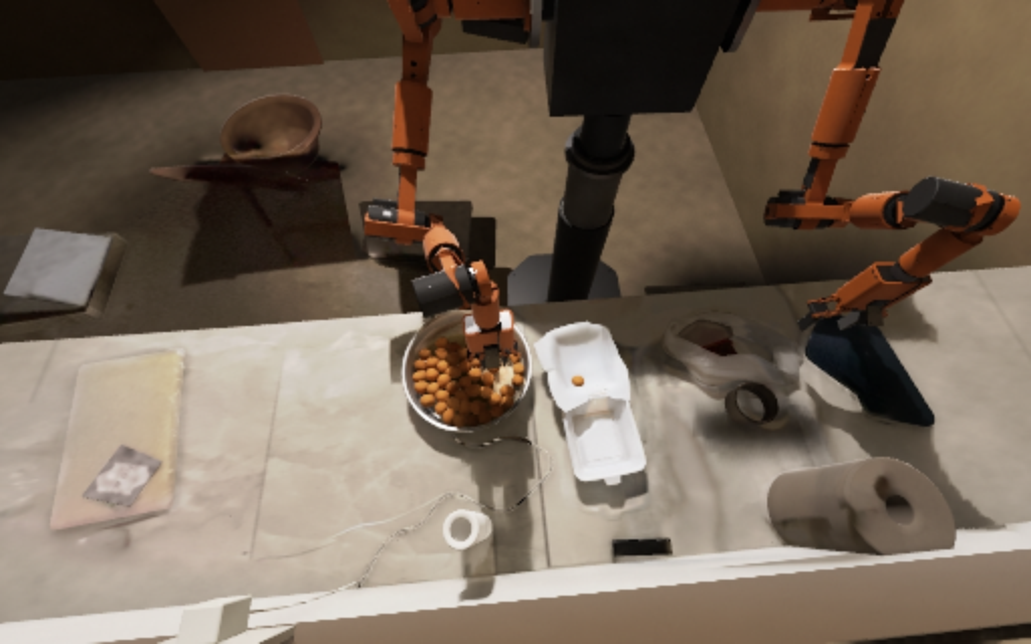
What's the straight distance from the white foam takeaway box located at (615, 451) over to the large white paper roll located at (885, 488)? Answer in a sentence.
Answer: A straight line from the white foam takeaway box located at (615, 451) to the large white paper roll located at (885, 488) would be 16.0 inches long.
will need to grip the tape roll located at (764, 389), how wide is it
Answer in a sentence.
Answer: The tape roll located at (764, 389) is approximately 3.8 inches in width.
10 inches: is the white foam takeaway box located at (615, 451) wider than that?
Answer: No
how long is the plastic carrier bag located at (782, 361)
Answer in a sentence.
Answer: The real-world length of the plastic carrier bag located at (782, 361) comes to approximately 11.3 inches.
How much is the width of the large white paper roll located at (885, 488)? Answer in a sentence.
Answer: For the large white paper roll located at (885, 488), the width is 5.1 inches.
